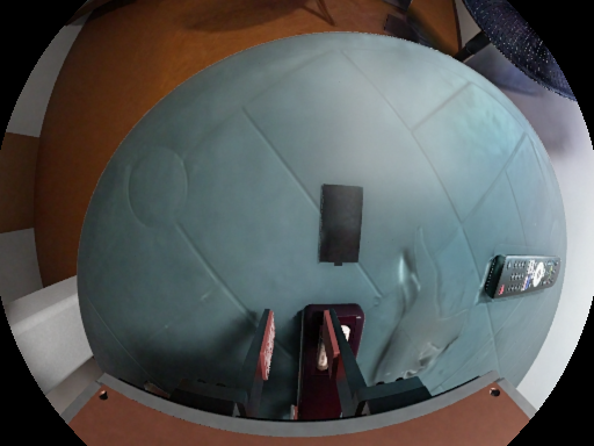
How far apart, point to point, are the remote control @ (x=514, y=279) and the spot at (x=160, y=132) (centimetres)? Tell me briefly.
Straight line: 36.8 cm.
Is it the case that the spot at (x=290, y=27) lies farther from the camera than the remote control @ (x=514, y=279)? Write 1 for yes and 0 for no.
1
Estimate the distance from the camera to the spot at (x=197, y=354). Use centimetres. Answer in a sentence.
I'd estimate 16.0 cm.
